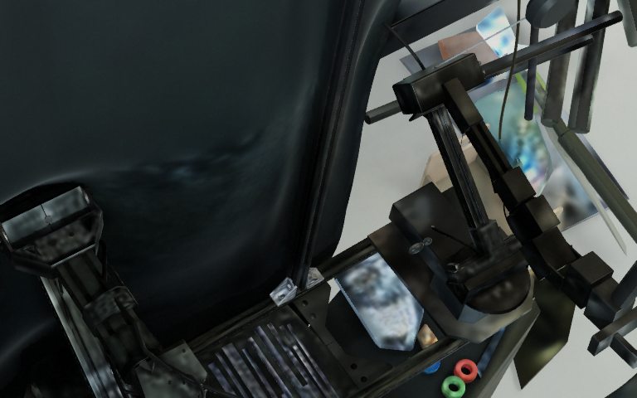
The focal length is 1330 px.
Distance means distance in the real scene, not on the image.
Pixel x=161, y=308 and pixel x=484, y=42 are 5 ft apart.
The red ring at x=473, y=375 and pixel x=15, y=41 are 3 ft apart.
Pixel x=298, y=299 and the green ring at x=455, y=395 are 1 ft apart.
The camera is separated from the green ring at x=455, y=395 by 6 ft.
